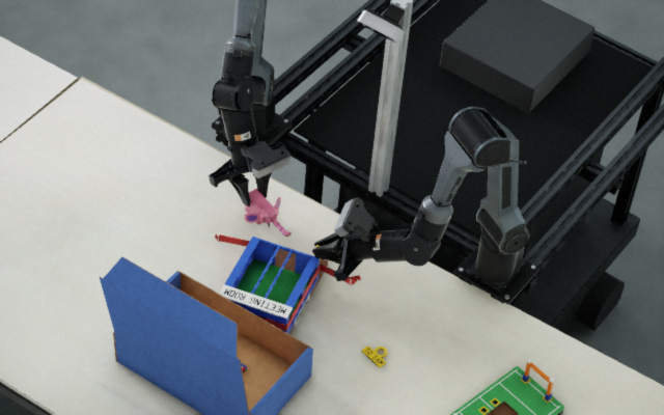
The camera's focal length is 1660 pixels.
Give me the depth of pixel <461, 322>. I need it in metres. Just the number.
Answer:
3.1
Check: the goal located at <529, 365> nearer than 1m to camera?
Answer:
no
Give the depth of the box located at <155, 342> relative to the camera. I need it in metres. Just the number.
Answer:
2.8
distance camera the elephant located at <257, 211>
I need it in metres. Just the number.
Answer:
3.2
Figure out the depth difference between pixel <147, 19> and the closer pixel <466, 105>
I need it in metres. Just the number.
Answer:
1.3
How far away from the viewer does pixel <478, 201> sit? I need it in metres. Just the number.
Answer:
3.3
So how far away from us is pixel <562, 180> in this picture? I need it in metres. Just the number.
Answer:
3.3
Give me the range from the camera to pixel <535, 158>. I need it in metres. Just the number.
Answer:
3.4
